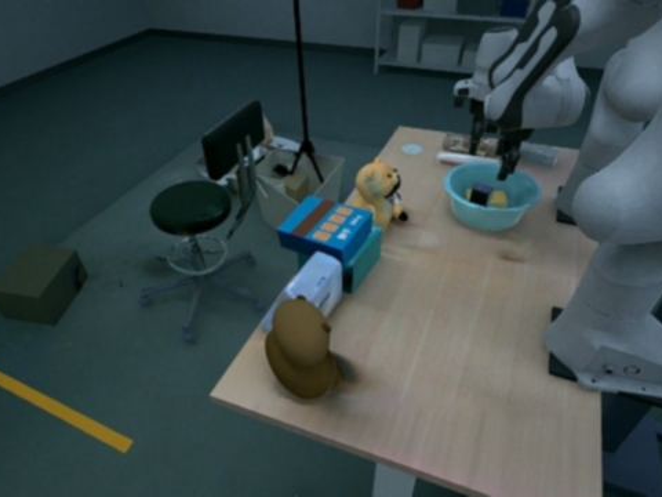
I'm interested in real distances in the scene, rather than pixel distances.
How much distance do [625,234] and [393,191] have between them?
1.932 ft

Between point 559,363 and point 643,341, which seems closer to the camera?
point 643,341

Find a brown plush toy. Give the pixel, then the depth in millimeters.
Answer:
(309, 355), 726 millimeters

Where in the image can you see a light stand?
(308, 147)

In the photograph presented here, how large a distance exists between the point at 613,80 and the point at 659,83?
0.317 feet

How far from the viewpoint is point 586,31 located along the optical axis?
0.709 metres

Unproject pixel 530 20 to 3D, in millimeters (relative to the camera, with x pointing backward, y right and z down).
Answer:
(-1031, 445, -513)

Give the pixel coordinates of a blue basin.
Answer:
(466, 176)

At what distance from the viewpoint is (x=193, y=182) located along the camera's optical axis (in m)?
1.744

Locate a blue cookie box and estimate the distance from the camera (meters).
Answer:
(345, 235), 0.938 meters

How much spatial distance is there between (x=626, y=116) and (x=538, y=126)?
216 mm

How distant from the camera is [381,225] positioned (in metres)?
1.091

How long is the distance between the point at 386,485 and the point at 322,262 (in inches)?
18.98

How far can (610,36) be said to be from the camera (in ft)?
2.317

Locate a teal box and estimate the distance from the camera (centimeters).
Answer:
[349, 276], 96.5 centimeters

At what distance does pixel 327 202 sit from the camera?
3.391ft

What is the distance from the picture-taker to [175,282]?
1.937 metres

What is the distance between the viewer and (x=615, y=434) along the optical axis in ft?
4.193

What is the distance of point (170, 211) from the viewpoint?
1.593 metres

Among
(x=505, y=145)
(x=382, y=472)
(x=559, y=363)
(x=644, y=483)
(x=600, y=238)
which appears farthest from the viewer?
(x=644, y=483)

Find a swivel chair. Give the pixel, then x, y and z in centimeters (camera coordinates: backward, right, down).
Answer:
(192, 203), at (-163.3, -51.2, -16.4)

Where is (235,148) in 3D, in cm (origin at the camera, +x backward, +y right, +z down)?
(-131.2, -28.5, -29.4)

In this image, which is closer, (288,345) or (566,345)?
(288,345)
